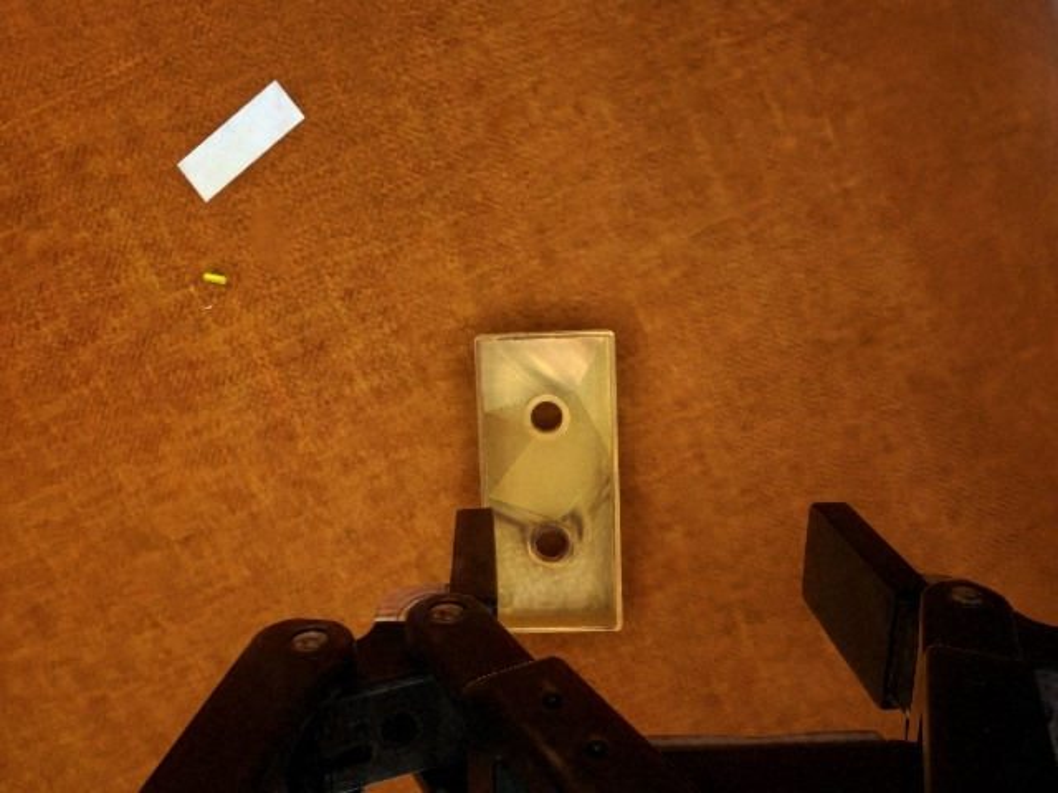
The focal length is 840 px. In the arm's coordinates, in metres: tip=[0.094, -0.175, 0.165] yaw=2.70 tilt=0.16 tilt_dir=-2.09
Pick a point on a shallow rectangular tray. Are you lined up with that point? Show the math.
Shallow rectangular tray: pixel (569, 484)
Spot straight below the gripper: (591, 465)
Offset right in the picture ≈ -0.006 m
Offset up in the picture ≈ -0.006 m
Picture right, in the arm's axes = (cos(yaw), sin(yaw)) = (cos(2.70), sin(2.70)) = (-0.904, 0.427)
Picture up, in the arm's axes = (-sin(yaw), cos(yaw)) = (-0.427, -0.904)
Move = offset right × picture right + offset up × picture up = -0.006 × (-0.904, 0.427) + (-0.006) × (-0.427, -0.904) = (0.008, 0.003) m
New position = tip + move = (0.094, -0.175) + (0.008, 0.003) = (0.102, -0.172) m
Distance to move = √(0.008² + 0.003²) = 0.009 m
Lined up (within 0.02 m)? 0.009 < 0.02, so yes
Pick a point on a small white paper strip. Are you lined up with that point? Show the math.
Small white paper strip: pixel (227, 151)
Spot straight below the gripper: (591, 465)
Offset right in the picture ≈ -0.104 m
Offset up in the picture ≈ 0.090 m
Picture right, in the arm's axes = (cos(yaw), sin(yaw)) = (cos(2.70), sin(2.70)) = (-0.904, 0.427)
Picture up, in the arm's axes = (-sin(yaw), cos(yaw)) = (-0.427, -0.904)
Move = offset right × picture right + offset up × picture up = -0.104 × (-0.904, 0.427) + 0.090 × (-0.427, -0.904) = (0.056, -0.126) m
New position = tip + move = (0.094, -0.175) + (0.056, -0.126) = (0.150, -0.301) m
Distance to move = √(0.056² + (-0.126)²) = 0.138 m
Lined up (within 0.02 m)? 0.138 ≥ 0.02, so no
